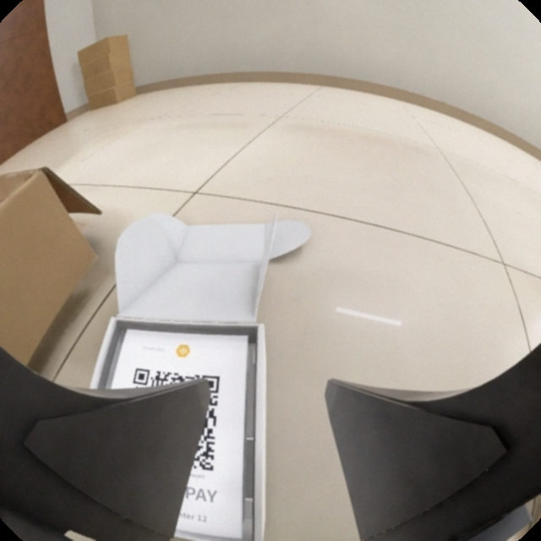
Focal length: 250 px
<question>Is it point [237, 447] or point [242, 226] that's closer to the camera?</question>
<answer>Point [237, 447]</answer>
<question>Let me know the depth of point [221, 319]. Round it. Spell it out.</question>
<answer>Eighteen centimetres</answer>
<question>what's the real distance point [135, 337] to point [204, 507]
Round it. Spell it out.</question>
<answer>Fourteen centimetres</answer>
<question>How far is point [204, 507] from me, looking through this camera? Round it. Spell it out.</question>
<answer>Ten centimetres</answer>
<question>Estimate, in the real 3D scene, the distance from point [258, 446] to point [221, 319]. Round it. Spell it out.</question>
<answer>Nine centimetres</answer>
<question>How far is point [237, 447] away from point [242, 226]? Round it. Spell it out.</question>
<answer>Thirty centimetres</answer>
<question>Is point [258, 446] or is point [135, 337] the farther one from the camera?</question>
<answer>Point [135, 337]</answer>
